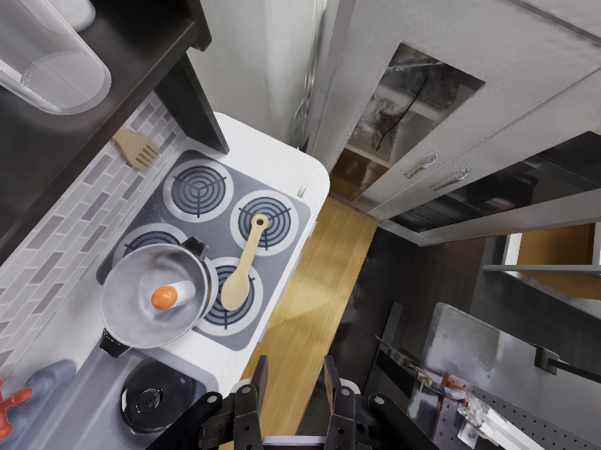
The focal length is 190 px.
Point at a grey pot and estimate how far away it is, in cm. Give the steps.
Location: (125, 311)
Edge pixels: (141, 247), (167, 343)
Apparent size = √((167 − 141)² + (343 − 247)²) = 99 px
Real size ≈ 12.5 cm
Depth = focal length × real size / apparent size = 190 × 12.5 / 99 = 24.0 cm
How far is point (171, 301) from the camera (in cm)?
23.5
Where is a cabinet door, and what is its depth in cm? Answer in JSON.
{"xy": [494, 177], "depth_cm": 56.6}
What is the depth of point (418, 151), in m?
0.592
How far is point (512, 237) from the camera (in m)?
1.218
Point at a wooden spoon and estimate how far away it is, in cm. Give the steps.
Location: (231, 301)
Edge pixels: (228, 310), (260, 214)
Apparent size = √((260 − 228)² + (310 − 214)²) = 101 px
Real size ≈ 15.8 cm
Depth = focal length × real size / apparent size = 190 × 15.8 / 101 = 29.7 cm
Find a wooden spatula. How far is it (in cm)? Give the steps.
Location: (131, 146)
Edge pixels: (125, 159), (142, 135)
Apparent size = √((142 − 125)² + (159 − 135)²) = 29 px
Real size ≈ 4.1 cm
Depth = focal length × real size / apparent size = 190 × 4.1 / 29 = 26.9 cm
